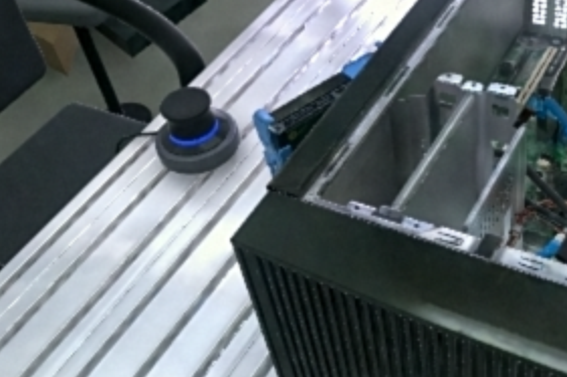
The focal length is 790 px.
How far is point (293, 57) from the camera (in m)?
0.819
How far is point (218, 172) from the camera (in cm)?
71.4
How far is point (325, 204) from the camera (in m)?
0.428
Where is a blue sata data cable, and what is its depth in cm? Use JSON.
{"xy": [545, 107], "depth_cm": 41.0}
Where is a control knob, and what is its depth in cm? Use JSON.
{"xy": [212, 138], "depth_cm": 71.1}
